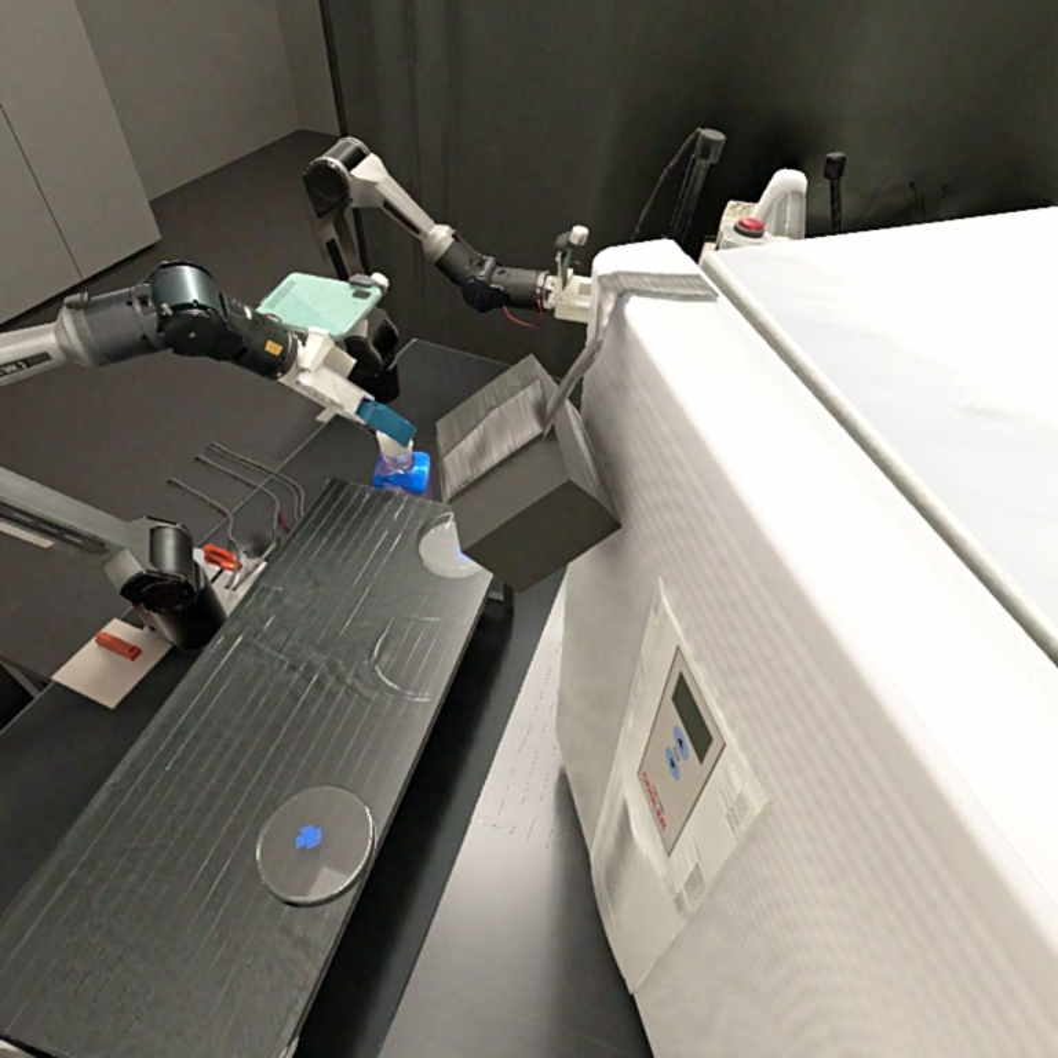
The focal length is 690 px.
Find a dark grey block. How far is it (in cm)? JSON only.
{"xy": [502, 521], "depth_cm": 29.0}
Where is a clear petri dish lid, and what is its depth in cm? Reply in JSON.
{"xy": [296, 854], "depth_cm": 55.8}
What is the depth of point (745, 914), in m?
0.255
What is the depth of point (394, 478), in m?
0.895
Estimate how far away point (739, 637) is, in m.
0.216
